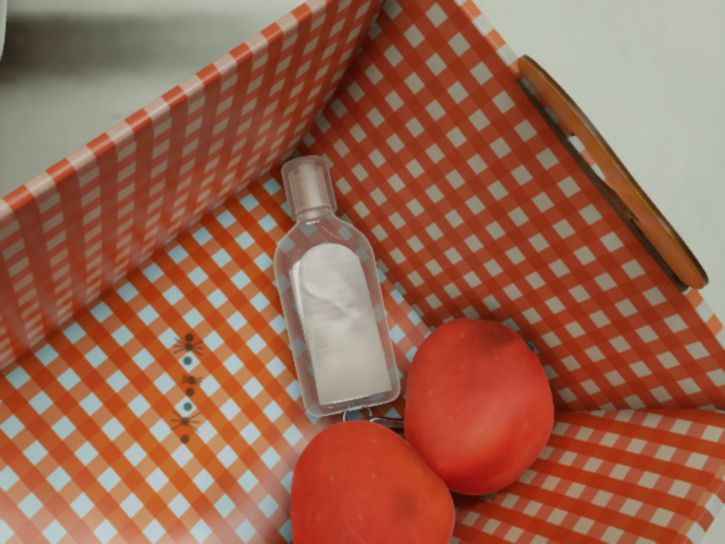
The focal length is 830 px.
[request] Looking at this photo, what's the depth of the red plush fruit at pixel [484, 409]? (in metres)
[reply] Roughly 0.250 metres
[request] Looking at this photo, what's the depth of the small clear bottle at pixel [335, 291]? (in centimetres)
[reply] Roughly 28.0 centimetres
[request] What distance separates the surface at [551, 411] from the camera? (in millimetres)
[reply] Roughly 273 millimetres
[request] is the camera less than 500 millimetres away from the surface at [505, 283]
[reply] Yes
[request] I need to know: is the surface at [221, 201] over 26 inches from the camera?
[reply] No
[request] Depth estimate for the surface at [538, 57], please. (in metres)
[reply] Roughly 0.377 metres
